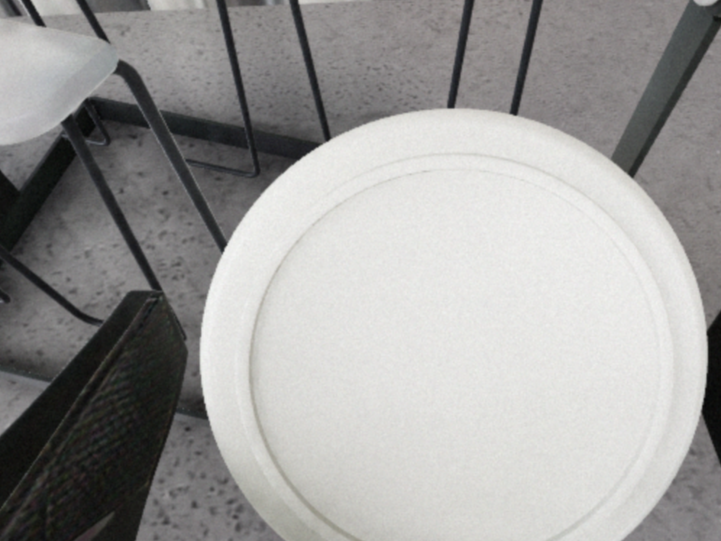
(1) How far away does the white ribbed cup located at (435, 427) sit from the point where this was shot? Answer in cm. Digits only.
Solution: 8.5
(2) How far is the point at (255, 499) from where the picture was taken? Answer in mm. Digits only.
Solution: 90
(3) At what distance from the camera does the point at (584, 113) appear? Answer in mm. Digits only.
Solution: 296
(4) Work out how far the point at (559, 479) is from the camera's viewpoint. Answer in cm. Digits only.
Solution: 8.4
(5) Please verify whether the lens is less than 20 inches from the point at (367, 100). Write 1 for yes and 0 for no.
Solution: 1
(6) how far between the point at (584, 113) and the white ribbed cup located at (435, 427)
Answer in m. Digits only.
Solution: 0.260
